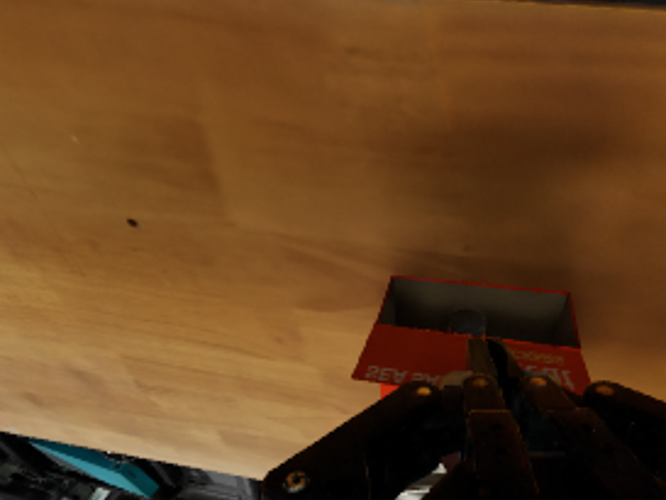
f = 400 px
What distance is pixel [237, 340] from the camera at, in centimetres?
Answer:
approx. 41.2 cm
Depth of pixel [450, 437] from the viewer, in centimetres?
Answer:
approx. 10.7 cm
is pixel [501, 496] closer than 10 cm to the camera
Reply YES or NO.
Answer:
YES
